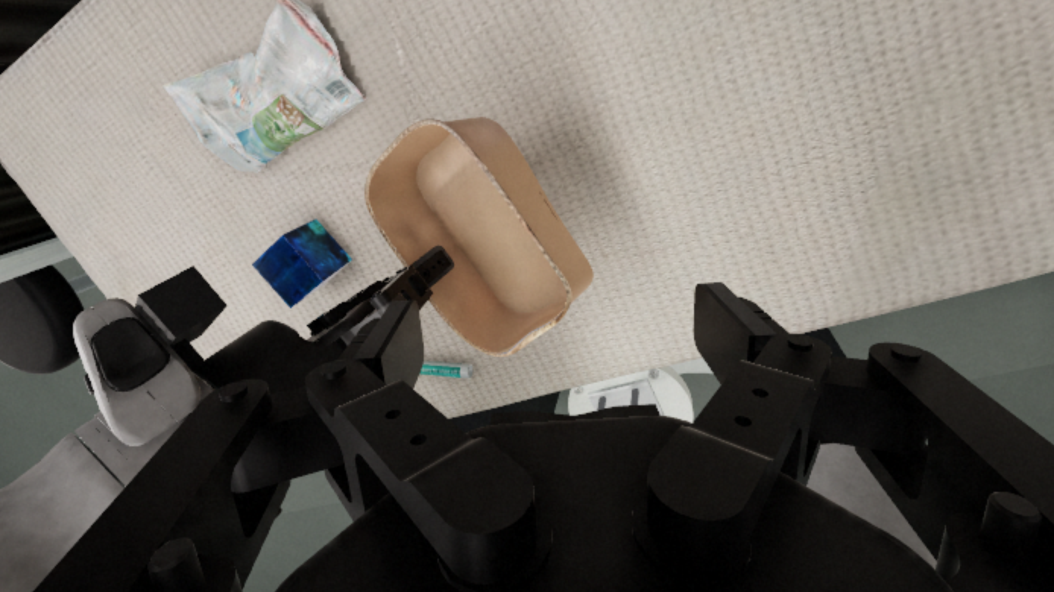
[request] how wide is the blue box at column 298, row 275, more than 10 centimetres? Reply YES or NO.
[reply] NO
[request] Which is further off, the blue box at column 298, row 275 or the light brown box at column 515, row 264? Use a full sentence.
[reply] In this photo, of the blue box at column 298, row 275 and the light brown box at column 515, row 264, the more distant one is the blue box.
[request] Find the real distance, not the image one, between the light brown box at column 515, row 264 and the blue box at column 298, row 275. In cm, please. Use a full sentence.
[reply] In the real scene, the light brown box at column 515, row 264 and the blue box at column 298, row 275 are separated by 26.9 centimetres, point to point.
